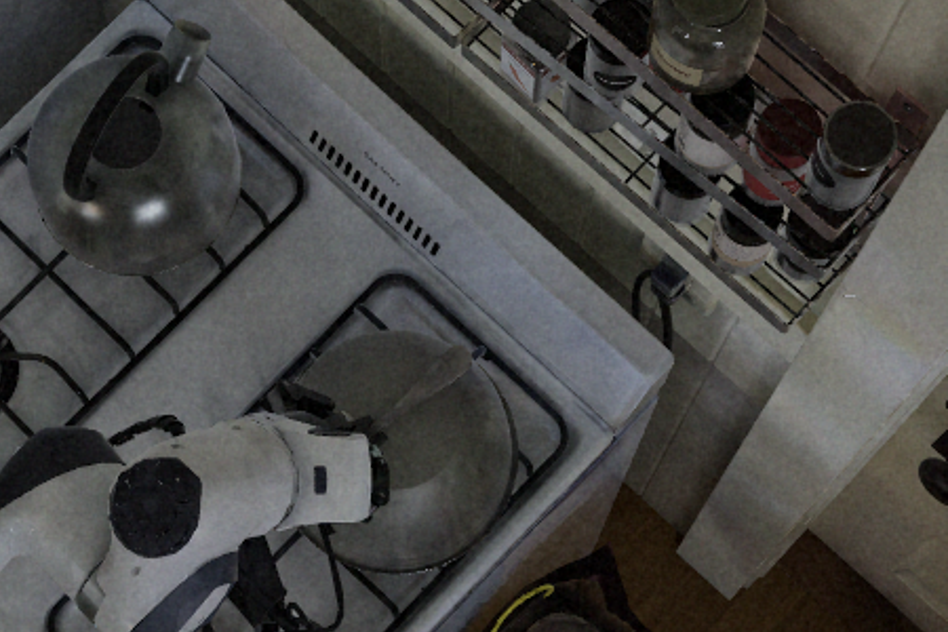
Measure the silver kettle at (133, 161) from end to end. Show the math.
Physical size ≈ 20.0 cm
Endpoints: (106, 57), (162, 272)
Size in the image = √((162 - 106)² + (272 - 57)²) = 222 px
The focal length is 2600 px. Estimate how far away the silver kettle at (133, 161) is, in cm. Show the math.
Distance from the camera = focal length × physical size / size in the image = 2600 × 20.0 / 222 = 234.2 cm
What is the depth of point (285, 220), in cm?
238.1
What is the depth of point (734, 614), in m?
3.168
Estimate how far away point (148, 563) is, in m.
1.805
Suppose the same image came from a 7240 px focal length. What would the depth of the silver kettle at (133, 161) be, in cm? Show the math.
Distance from the camera = focal length × physical size / size in the image = 7240 × 20.0 / 222 = 652.3 cm
